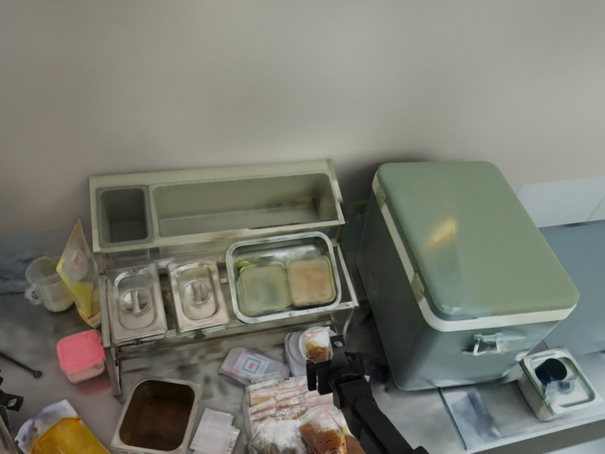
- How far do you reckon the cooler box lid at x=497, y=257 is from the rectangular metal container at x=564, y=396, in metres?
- About 0.43 metres.
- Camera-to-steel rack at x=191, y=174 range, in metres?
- About 1.28 metres.
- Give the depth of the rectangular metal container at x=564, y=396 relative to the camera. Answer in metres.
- About 1.33 metres.
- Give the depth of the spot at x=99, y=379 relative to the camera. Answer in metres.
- About 1.31 metres.
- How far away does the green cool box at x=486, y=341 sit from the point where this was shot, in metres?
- About 1.19 metres.
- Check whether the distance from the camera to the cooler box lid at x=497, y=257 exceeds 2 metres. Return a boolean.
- False
